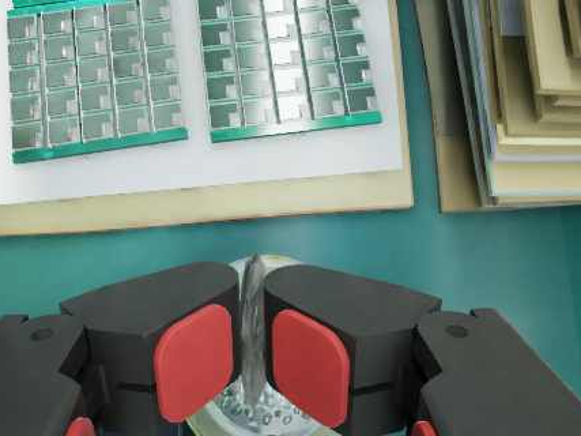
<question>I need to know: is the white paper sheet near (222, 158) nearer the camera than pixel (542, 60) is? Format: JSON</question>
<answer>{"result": false}</answer>
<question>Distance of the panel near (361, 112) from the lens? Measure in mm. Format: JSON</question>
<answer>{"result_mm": 302}</answer>
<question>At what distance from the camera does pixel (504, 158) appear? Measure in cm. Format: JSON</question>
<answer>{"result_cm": 25.6}</answer>
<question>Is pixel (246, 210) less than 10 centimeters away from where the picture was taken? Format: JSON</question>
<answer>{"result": false}</answer>
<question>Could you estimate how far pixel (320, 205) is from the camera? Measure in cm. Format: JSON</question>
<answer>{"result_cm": 29.5}</answer>
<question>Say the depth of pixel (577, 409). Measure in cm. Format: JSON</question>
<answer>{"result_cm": 11.1}</answer>
